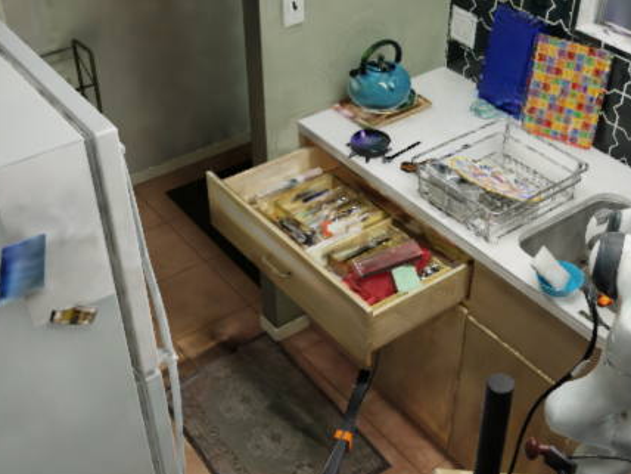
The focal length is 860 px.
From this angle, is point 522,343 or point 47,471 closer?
point 47,471

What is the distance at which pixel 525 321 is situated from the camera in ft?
7.371

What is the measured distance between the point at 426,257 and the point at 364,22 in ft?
2.725

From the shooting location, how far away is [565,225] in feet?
8.024

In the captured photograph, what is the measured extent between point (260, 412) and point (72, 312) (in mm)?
1614

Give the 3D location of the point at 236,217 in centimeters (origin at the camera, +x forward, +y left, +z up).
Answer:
(260.6, 23.7, 5.7)

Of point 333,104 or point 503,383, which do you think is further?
point 333,104

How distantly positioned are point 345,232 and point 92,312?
115.2 centimetres

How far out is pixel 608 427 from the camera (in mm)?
1544

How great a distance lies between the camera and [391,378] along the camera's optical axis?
296.0 cm

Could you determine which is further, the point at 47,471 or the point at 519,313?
the point at 519,313

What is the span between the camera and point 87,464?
173.6 centimetres

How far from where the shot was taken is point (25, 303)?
1.444m

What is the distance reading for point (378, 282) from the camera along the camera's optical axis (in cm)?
236.9

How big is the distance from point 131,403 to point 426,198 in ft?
3.608

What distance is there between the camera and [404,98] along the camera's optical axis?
2771 mm

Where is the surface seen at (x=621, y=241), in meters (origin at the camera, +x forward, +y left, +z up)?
(1.421, -0.508, -0.007)
